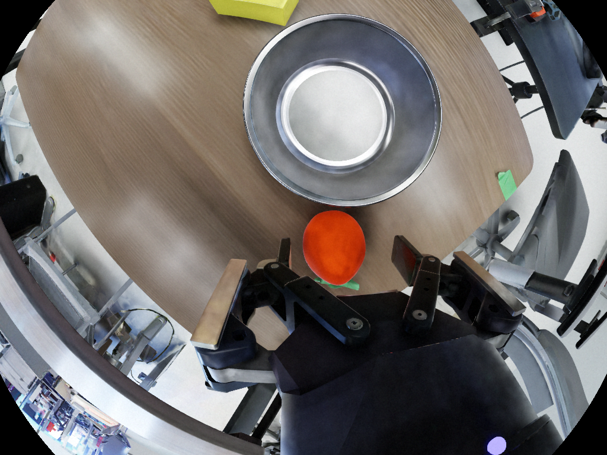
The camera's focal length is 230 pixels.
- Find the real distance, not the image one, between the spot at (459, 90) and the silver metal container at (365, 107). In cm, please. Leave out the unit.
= 9.5
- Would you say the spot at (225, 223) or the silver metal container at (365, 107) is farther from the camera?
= spot at (225, 223)
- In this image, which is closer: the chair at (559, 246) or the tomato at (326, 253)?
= tomato
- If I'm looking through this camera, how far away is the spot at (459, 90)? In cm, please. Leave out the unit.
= 14.7
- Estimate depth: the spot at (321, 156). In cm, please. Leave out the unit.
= 16.9
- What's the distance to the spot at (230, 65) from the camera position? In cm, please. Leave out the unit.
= 14.2
